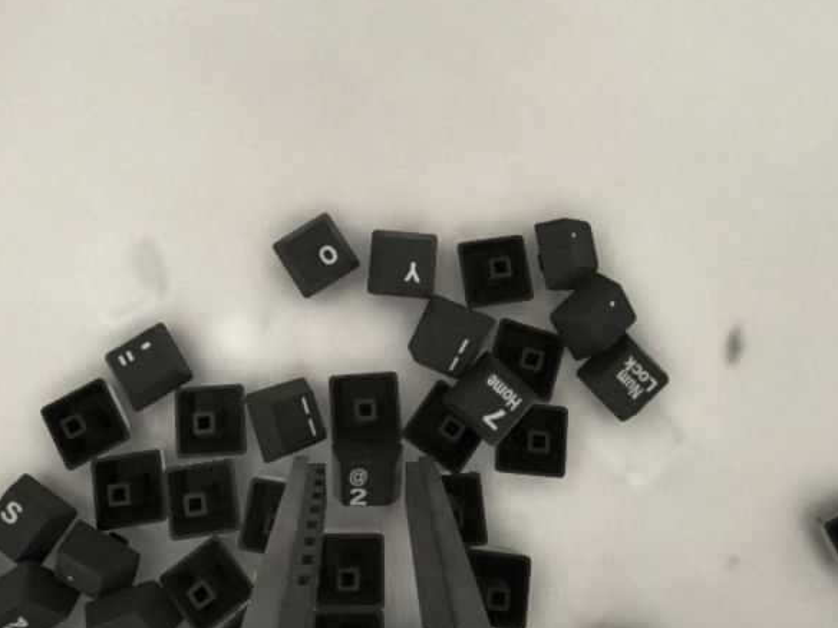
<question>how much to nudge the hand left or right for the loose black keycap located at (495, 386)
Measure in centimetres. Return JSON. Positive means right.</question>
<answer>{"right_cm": 3.3}</answer>
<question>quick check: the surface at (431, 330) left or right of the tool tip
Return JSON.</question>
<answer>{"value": "right"}</answer>
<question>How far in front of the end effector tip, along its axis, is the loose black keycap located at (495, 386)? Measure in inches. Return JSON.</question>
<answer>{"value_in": 0.4}</answer>
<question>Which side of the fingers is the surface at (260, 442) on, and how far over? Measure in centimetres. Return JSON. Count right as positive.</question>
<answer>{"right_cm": -2.6}</answer>
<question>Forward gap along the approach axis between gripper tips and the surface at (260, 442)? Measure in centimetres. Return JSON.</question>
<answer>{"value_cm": 0.8}</answer>
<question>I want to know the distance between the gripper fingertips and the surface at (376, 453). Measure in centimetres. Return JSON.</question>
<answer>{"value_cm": 0.7}</answer>
